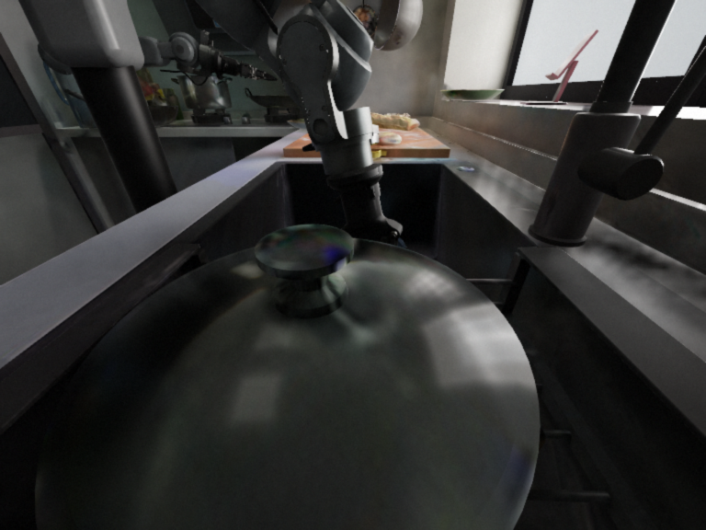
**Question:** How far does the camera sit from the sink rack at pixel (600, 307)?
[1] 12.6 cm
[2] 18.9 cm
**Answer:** [2]

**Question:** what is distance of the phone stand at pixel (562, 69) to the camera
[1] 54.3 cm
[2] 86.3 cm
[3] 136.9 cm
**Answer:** [1]

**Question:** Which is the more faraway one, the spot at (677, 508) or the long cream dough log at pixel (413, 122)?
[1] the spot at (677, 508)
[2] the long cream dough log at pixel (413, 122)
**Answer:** [2]

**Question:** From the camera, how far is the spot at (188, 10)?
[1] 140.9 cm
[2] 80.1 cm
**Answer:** [1]

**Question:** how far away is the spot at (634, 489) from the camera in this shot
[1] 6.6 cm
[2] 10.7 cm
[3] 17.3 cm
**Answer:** [3]

